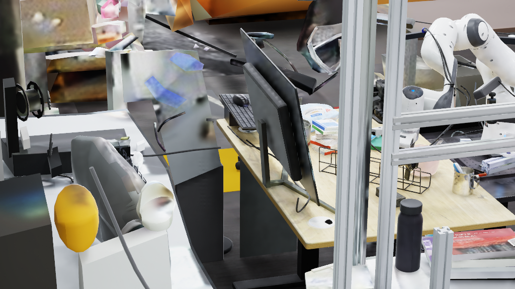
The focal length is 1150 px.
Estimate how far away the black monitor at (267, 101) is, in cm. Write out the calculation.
Physical size ≈ 61.3 cm
Edge pixels: (246, 33), (297, 193)
Size in the image = √((297 - 246)² + (193 - 33)²) = 168 px
Distance from the camera = focal length × physical size / size in the image = 1150 × 61.3 / 168 = 419.6 cm
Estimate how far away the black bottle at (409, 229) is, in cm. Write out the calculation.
Physical size ≈ 23.7 cm
Edge pixels: (407, 272), (411, 198)
Size in the image = √((411 - 407)² + (272 - 198)²) = 74 px
Distance from the camera = focal length × physical size / size in the image = 1150 × 23.7 / 74 = 368.3 cm
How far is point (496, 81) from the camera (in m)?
3.882
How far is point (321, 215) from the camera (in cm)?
394.2
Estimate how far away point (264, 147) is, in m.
4.096
